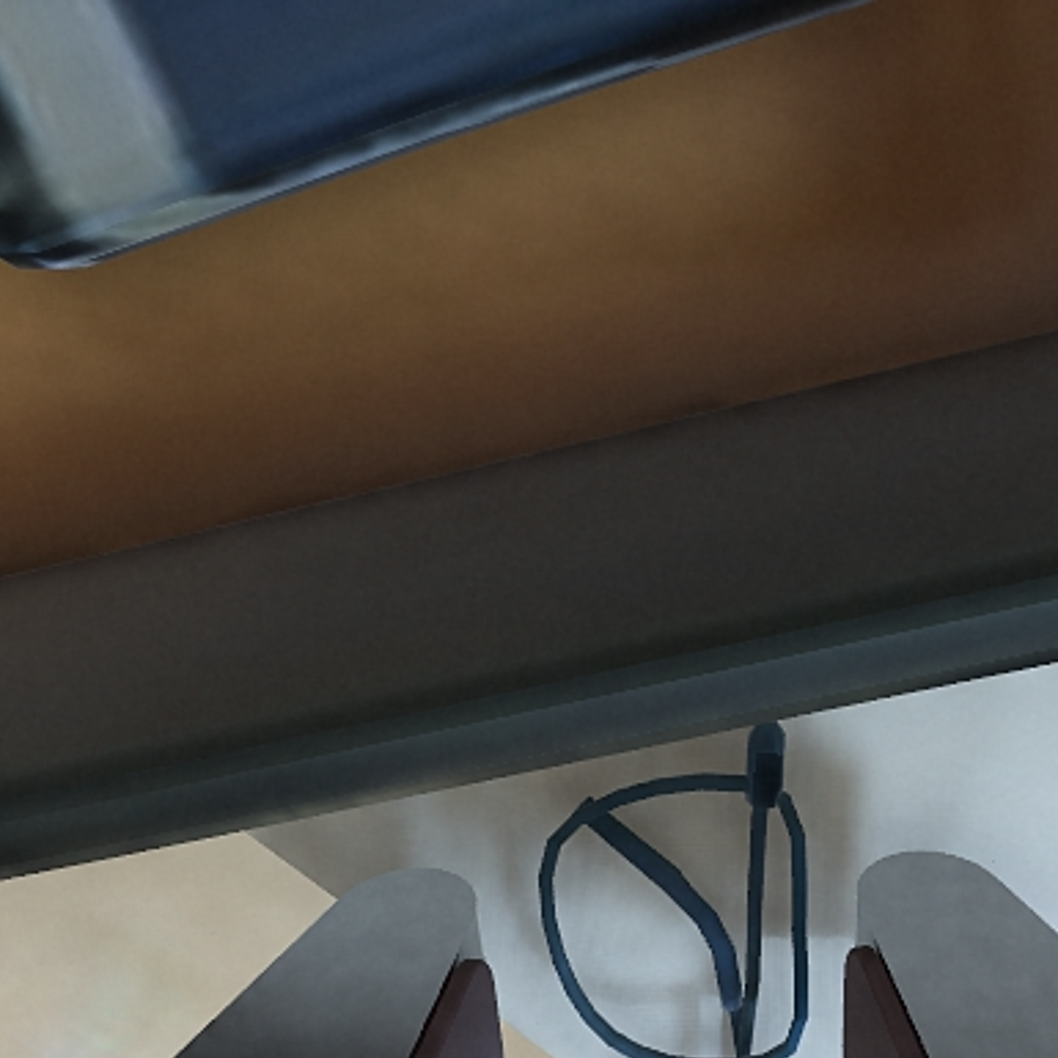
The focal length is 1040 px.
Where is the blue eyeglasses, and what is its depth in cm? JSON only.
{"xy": [765, 757], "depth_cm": 14.6}
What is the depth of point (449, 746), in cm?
7.3
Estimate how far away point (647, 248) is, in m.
0.134
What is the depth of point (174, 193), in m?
0.116
